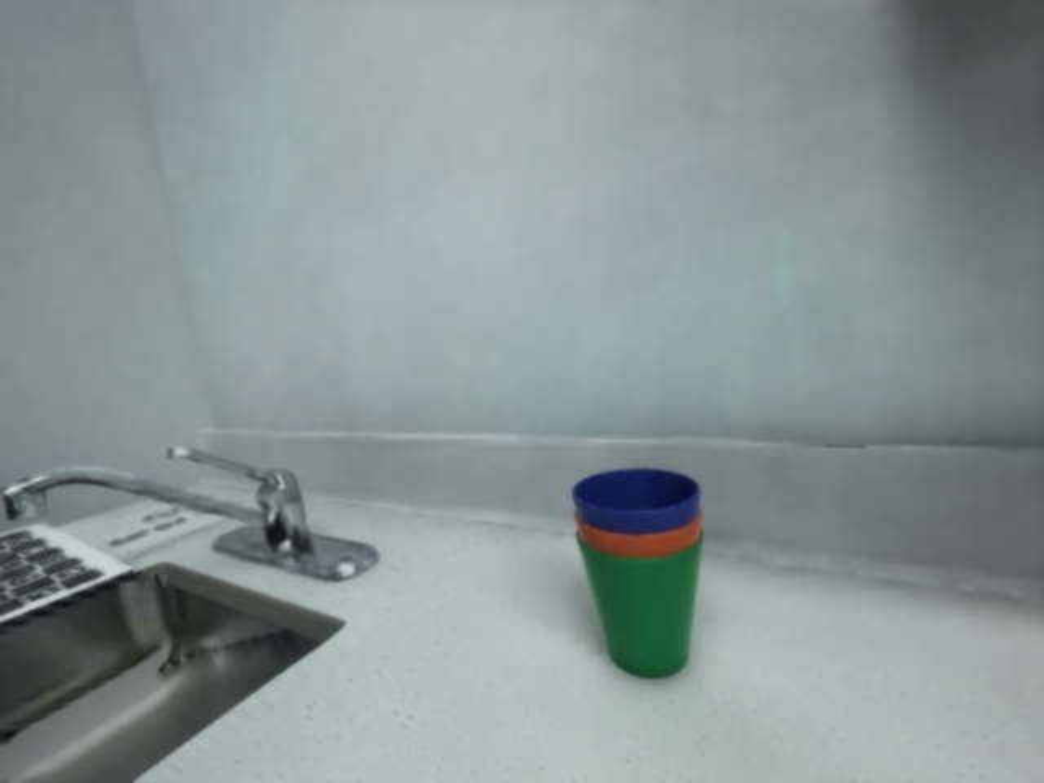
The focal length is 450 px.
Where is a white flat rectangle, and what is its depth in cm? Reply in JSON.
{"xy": [149, 537], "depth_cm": 61.2}
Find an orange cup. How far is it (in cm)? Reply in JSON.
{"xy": [664, 548], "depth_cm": 25.3}
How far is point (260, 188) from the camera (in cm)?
69.1
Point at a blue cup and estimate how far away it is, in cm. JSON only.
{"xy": [623, 491], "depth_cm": 32.4}
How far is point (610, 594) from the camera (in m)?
0.269
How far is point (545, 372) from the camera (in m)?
0.500
